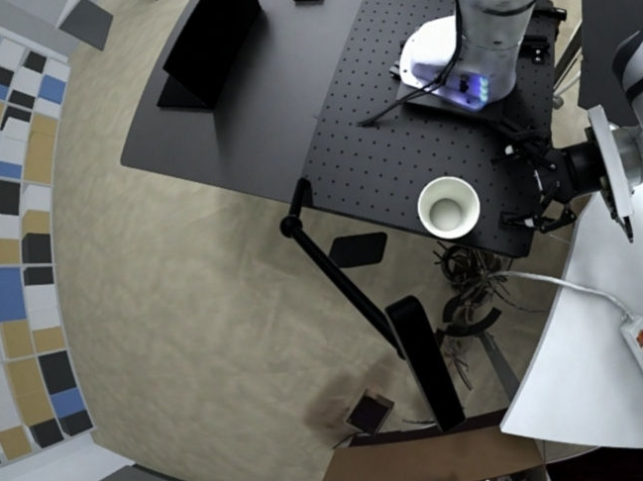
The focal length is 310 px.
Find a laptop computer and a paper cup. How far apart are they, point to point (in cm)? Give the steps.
Laptop computer: at (224, 36), depth ≈ 56.3 cm
Paper cup: at (457, 218), depth ≈ 52.6 cm
Gap in the image plane ≈ 66.8 cm
Depth gap = 56.3 - 52.6 = 3.7 cm
Distance = sqrt(gap in the image plane^2 + depth gap^2) = sqrt(66.8^2 + 3.7^2) = 66.9 cm
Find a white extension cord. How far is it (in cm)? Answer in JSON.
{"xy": [641, 341], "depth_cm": 42.4}
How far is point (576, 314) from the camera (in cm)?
49.9
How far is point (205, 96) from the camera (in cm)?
60.2
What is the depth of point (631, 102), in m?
0.254
